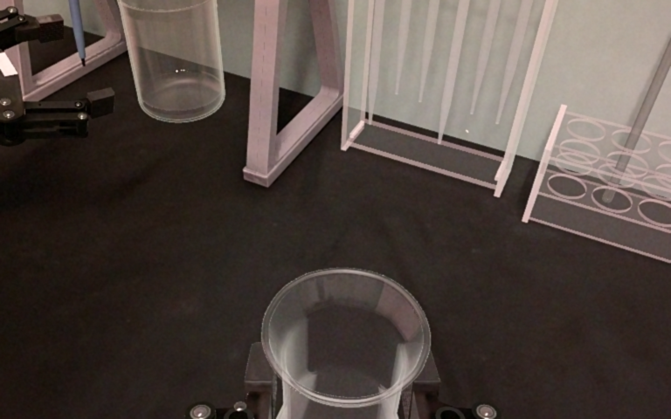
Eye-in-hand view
Taking depth into account, what's the distance between the clear glass beaker seen at (176, 41) and the low test tube rack seen at (585, 213), in cm? Tell me briefly. Close to 39 cm.
what depth is the long thin rod seen at (661, 72) at
I need it in cm. Answer in a sentence. I'd say 45 cm.
I'm trying to figure out if the translucent tube seen at (510, 69) or the clear glass beaker seen at (176, 41) is closer to the camera. Which? Tell me briefly. Closer: the translucent tube
How long would a straight line from the tall clear rack seen at (361, 10) to the translucent tube seen at (510, 69) be, in cm? Tell me briefly. roughly 13 cm
